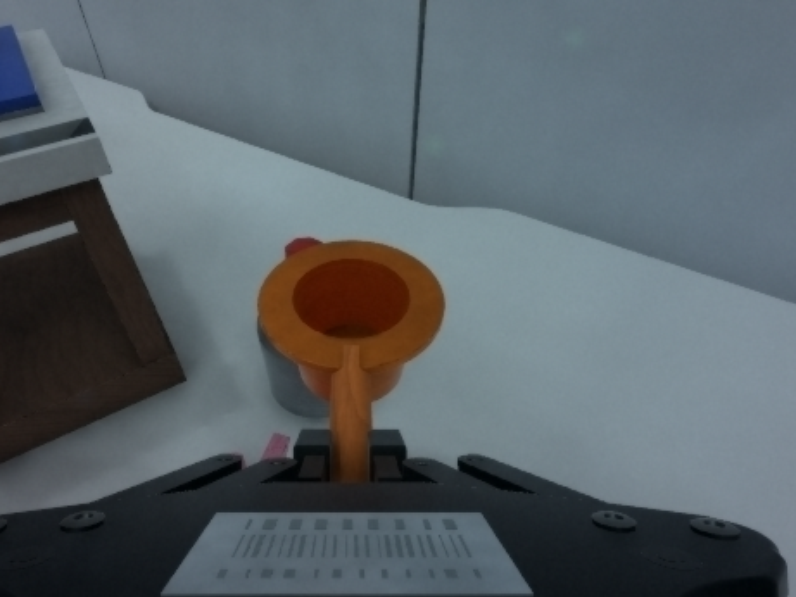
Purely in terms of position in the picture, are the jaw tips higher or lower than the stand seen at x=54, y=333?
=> The jaw tips are lower in the picture.
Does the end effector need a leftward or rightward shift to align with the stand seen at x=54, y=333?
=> I'd say left.
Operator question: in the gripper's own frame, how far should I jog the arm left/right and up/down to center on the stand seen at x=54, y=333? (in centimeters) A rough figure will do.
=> It's 15 cm left and 3 cm up in the gripper's frame.
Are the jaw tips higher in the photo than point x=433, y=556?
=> Yes.
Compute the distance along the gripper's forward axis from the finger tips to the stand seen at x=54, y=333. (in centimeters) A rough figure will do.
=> Approx. 14 cm.
